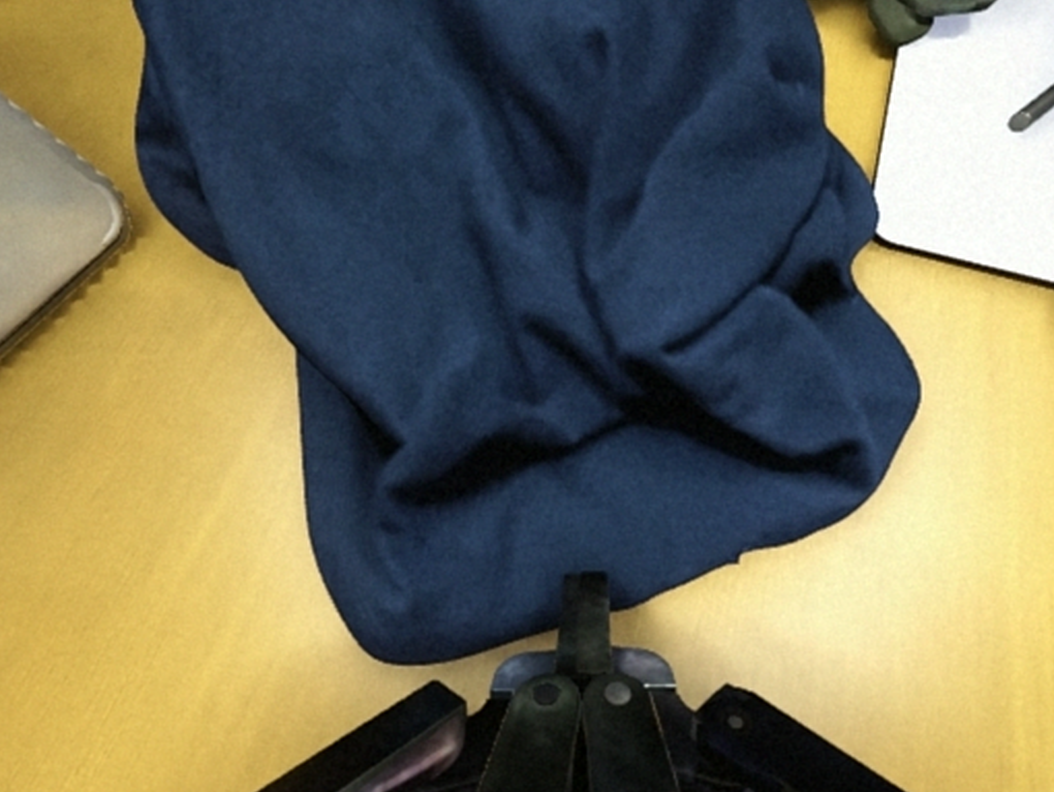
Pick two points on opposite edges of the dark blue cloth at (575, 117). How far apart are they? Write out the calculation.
Actual size ≈ 19.3 cm
Opposite edges: (196, 248), (820, 33)
Size in pixels = sqrt((820 - 196)^2 + (248 - 33)^2) = 660 px
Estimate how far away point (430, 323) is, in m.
0.123
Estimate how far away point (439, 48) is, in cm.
13.1
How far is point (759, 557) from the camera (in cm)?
13.8
